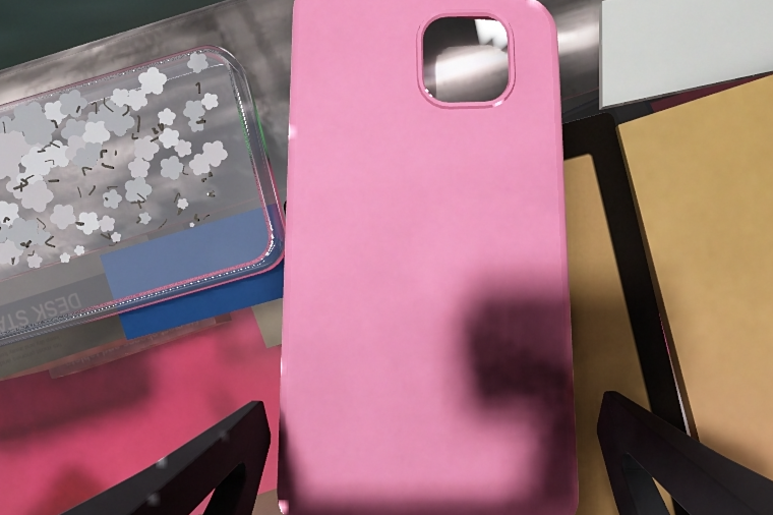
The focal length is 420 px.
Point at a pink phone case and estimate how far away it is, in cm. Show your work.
Pixel: (469, 356)
Edges: (284, 253), (567, 258)
Apparent span = sqrt((567 - 284)^2 + (258 - 253)^2) = 283 px
Real span ≈ 7.8 cm
Depth = focal length * real span / apparent span = 420 * 7.8 / 283 = 11.6 cm
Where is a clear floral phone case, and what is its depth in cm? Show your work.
Pixel: (149, 166)
Edges: (47, 90), (108, 316)
Apparent span = sqrt((108 - 47)^2 + (316 - 90)^2) = 234 px
Real span ≈ 6.7 cm
Depth = focal length * real span / apparent span = 420 * 6.7 / 234 = 12.0 cm
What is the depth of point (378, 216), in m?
0.117
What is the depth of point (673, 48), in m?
0.134
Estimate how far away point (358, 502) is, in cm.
11.3
